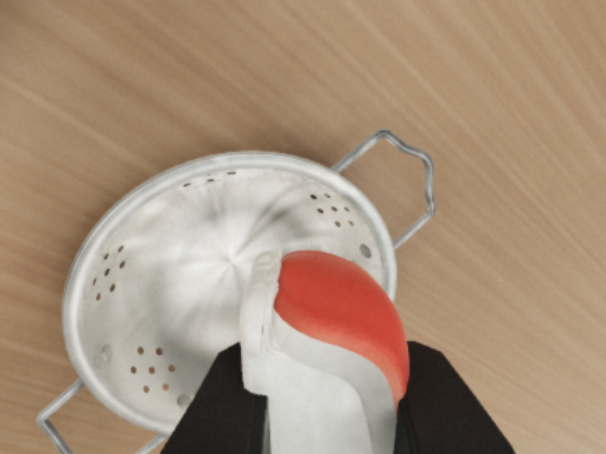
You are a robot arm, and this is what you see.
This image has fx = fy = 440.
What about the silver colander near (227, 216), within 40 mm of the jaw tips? no
